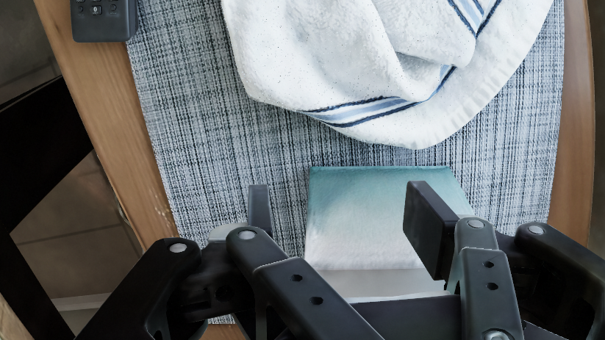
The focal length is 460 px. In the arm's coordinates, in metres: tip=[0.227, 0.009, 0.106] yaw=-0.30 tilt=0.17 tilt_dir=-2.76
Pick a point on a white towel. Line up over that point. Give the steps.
White towel: pixel (353, 6)
Spot straight below the gripper: (328, 94)
Gap right in the picture ~ 0.014 m
Gap up in the picture ~ 0.061 m
Picture right, in the arm's axes = (cos(yaw), sin(yaw)) = (cos(-0.30), sin(-0.30)) = (0.955, -0.296)
Picture up, in the arm's axes = (-sin(yaw), cos(yaw)) = (0.296, 0.955)
Move = gap right * picture right + gap up * picture up = 0.014 * (0.955, -0.296) + 0.061 * (0.296, 0.955) = (0.031, 0.054) m
New position = tip + move = (0.227, 0.009) + (0.031, 0.054) = (0.258, 0.063) m
Distance to move = sqrt(0.031**2 + 0.054**2) = 0.062 m
Lined up to begin with (within 0.02 m)? 0.062 >= 0.02, so no
